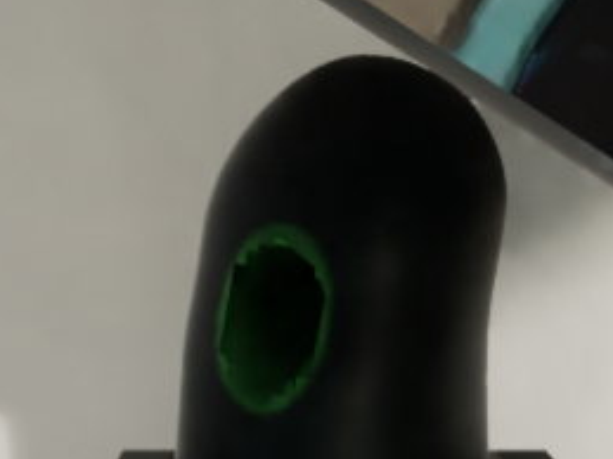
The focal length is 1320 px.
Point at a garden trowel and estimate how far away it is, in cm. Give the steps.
Position in the image: (377, 207)
Opposite edges: (182, 348), (487, 360)
Size in the image = sqrt((487 - 182)**2 + (360 - 348)**2) = 305 px
True size ~ 2.6 cm
Distance = focal length * true size / size in the image = 1320 * 2.6 / 305 = 11.3 cm
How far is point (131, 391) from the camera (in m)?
0.193
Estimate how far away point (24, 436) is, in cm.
19.7
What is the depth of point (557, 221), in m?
0.182
